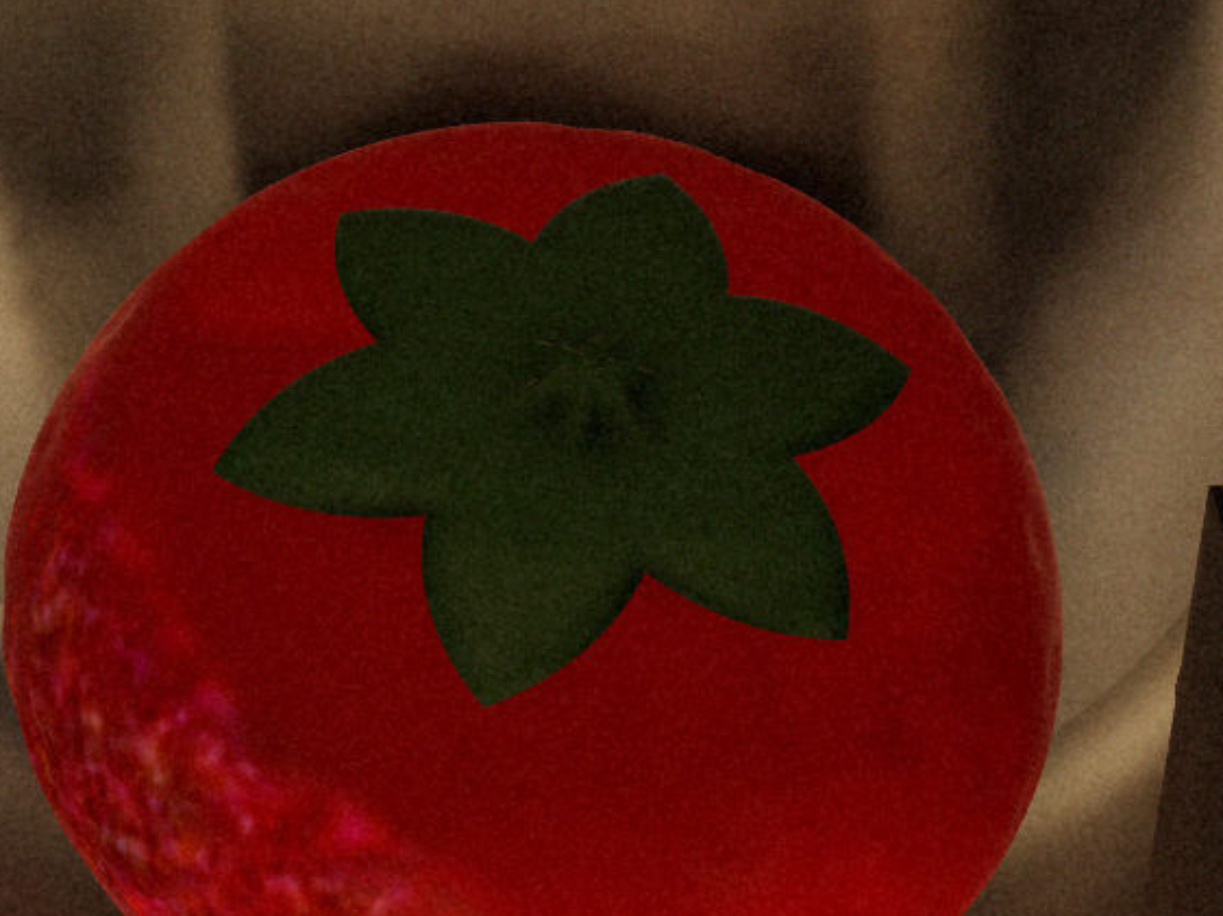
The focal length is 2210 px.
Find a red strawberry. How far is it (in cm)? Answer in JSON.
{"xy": [394, 664], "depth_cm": 7.4}
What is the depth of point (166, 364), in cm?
8.0
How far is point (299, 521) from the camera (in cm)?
7.6
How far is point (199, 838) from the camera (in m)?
0.075
